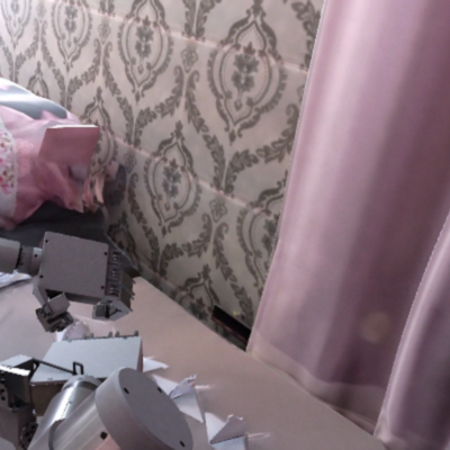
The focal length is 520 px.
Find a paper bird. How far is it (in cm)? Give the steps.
Location: (215, 431)
Edge pixels: (207, 430), (246, 430)
Size in pixels = 246 − 207 = 39 px
Physical size ≈ 6.5 cm
Depth = focal length × physical size / size in pixels = 520 × 6.5 / 39 = 86.7 cm
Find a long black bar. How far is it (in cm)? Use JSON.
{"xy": [241, 333], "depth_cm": 125.8}
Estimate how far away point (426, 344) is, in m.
0.780
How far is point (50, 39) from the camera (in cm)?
165.7
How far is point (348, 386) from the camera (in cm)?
96.7
